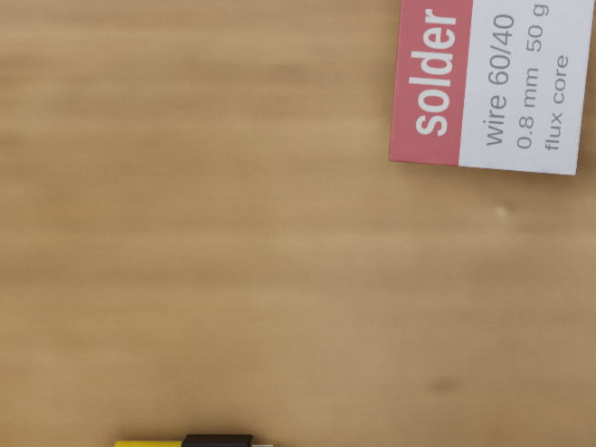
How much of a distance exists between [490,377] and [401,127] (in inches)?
2.86

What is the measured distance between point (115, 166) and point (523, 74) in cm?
9.6

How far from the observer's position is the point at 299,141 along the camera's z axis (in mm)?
224

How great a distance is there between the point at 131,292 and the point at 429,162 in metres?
0.08

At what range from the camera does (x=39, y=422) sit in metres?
0.24

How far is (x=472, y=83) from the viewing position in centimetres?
18.3

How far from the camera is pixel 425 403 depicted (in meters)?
0.23

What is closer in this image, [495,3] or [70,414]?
[495,3]

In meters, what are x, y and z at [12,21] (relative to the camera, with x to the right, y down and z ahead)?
(-0.063, -0.045, 0.226)

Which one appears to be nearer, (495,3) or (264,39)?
(495,3)

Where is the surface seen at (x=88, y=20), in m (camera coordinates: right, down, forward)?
(-0.046, -0.045, 0.224)

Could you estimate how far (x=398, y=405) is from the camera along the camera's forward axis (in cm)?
23.3

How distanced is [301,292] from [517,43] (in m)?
0.08

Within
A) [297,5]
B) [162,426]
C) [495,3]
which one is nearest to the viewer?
[495,3]

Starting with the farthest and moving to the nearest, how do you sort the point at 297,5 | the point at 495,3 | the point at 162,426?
1. the point at 162,426
2. the point at 297,5
3. the point at 495,3

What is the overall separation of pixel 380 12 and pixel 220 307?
76mm

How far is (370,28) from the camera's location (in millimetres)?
217

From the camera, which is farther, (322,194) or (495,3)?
(322,194)

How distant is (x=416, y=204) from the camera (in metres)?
0.22

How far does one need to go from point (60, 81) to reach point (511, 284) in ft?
0.36

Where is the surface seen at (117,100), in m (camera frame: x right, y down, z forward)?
(-0.040, -0.027, 0.227)

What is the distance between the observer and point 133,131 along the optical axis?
0.748 feet

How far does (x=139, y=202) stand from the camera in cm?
23.1
